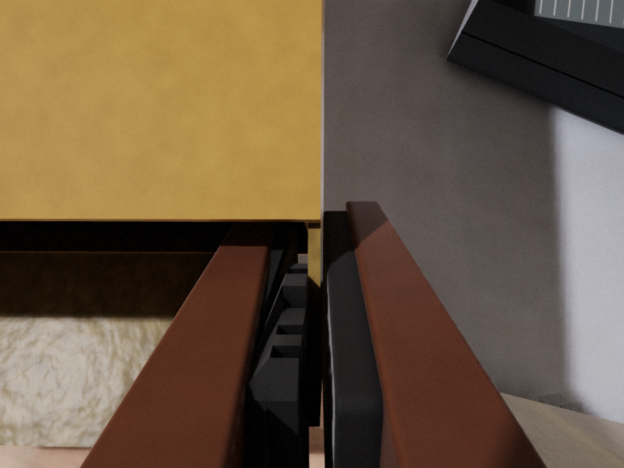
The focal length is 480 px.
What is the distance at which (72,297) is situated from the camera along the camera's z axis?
3.16 inches

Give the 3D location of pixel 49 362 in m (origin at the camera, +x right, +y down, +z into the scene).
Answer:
(-0.042, 0.021, 0.077)

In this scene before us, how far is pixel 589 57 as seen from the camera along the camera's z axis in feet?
0.568

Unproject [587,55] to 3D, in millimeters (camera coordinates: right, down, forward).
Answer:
(100, -65, 173)

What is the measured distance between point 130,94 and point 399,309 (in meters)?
0.032

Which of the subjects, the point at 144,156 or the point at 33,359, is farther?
the point at 33,359

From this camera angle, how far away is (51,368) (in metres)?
0.076

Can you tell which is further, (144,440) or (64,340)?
(64,340)

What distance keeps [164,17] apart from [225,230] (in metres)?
0.041

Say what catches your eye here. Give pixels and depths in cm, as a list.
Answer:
- black smartwatch box (587, 102): 19.8 cm

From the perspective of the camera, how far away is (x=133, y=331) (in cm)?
7.8

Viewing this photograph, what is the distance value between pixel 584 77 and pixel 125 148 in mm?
193

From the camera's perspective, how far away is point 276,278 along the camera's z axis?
4.5 centimetres

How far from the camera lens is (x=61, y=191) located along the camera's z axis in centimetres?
4.5

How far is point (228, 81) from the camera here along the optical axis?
46 millimetres

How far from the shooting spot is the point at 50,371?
7.6cm

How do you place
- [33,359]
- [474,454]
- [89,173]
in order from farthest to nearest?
[33,359] → [89,173] → [474,454]
